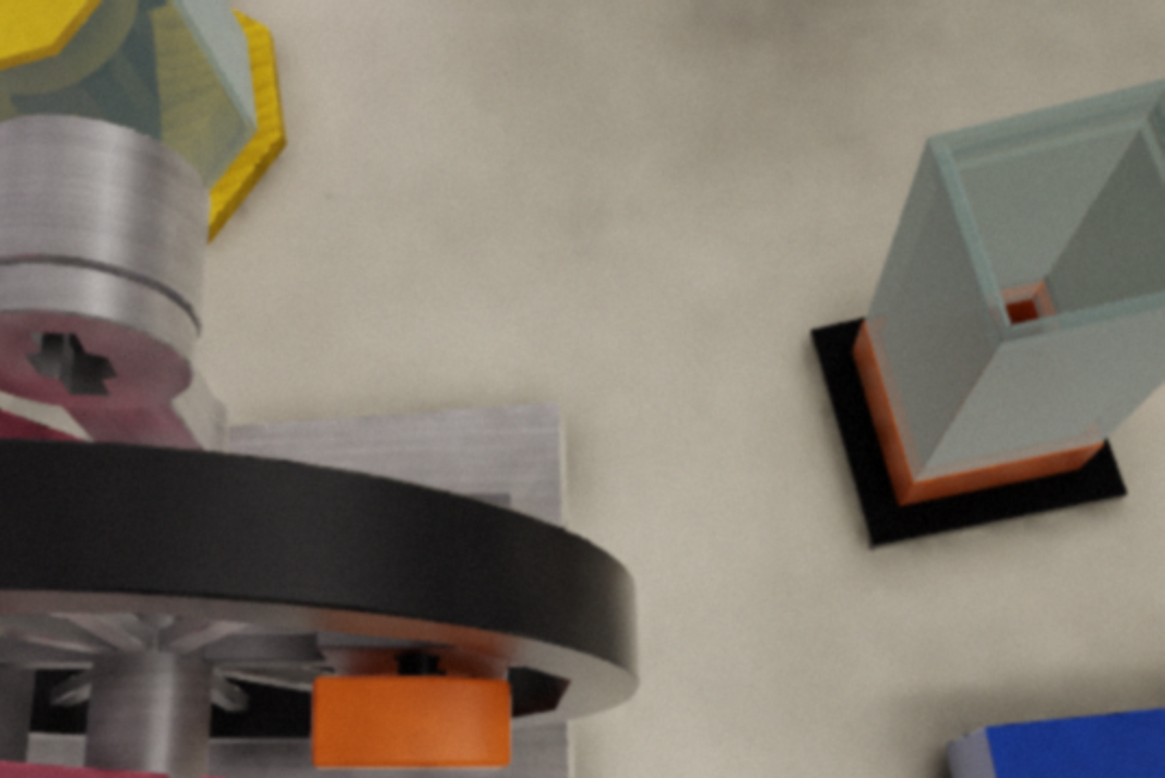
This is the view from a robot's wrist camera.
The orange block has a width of 2 centimetres.
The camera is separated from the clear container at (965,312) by 16 centimetres.
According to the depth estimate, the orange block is 12 centimetres from the camera.
